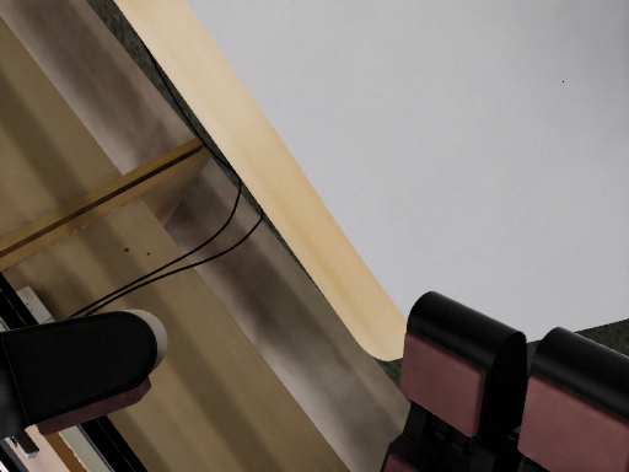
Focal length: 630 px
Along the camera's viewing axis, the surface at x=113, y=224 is 1.54 m out.
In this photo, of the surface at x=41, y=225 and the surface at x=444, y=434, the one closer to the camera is the surface at x=444, y=434.
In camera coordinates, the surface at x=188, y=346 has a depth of 1.51 m.
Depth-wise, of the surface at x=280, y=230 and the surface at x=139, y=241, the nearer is the surface at x=280, y=230.
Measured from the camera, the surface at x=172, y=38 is 0.50 m away.
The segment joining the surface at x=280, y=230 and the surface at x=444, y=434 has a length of 0.37 m.
